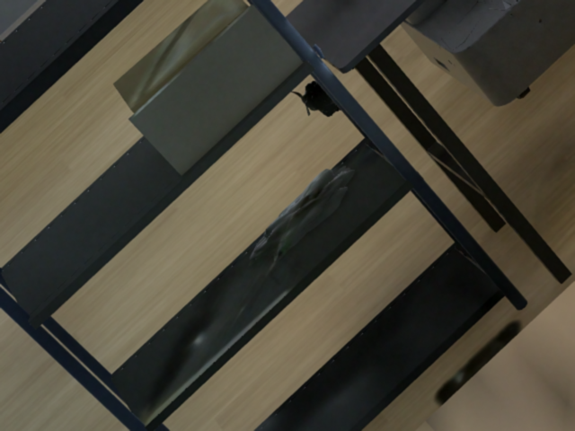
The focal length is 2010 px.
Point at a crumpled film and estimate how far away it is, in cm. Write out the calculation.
Position in the image: (327, 189)
Opposite edges: (257, 264), (350, 168)
Size in the image = √((350 − 257)² + (264 − 168)²) = 134 px
Real size ≈ 29.2 cm
Depth = focal length × real size ÷ size in the image = 2010 × 29.2 ÷ 134 = 438.0 cm
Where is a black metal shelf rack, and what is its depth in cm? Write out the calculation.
Position in the image: (124, 186)
Opposite edges: (122, 422), (394, 145)
Size in the image = √((394 − 122)² + (422 − 145)²) = 388 px
Real size ≈ 80.2 cm
Depth = focal length × real size ÷ size in the image = 2010 × 80.2 ÷ 388 = 415.5 cm
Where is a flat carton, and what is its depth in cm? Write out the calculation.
Position in the image: (229, 71)
Opposite edges: (155, 147), (277, 33)
Size in the image = √((277 − 155)² + (147 − 33)²) = 167 px
Real size ≈ 33.0 cm
Depth = focal length × real size ÷ size in the image = 2010 × 33.0 ÷ 167 = 397.2 cm
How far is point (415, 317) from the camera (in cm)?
450.1
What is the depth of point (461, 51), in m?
4.823
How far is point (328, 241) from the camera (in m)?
4.220
